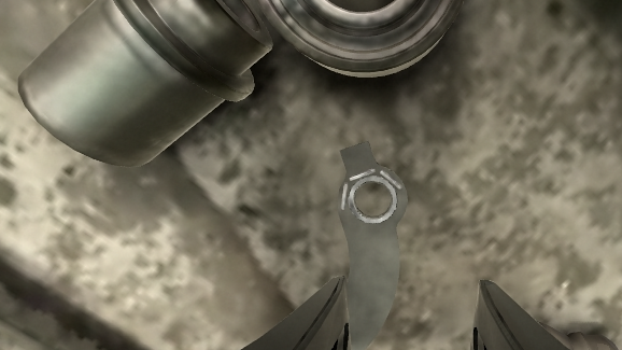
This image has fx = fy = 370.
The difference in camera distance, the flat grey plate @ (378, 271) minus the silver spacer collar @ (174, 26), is 29 mm.
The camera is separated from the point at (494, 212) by 102 mm.
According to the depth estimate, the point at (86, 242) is 131 mm from the camera.
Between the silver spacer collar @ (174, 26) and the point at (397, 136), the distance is 57 mm.
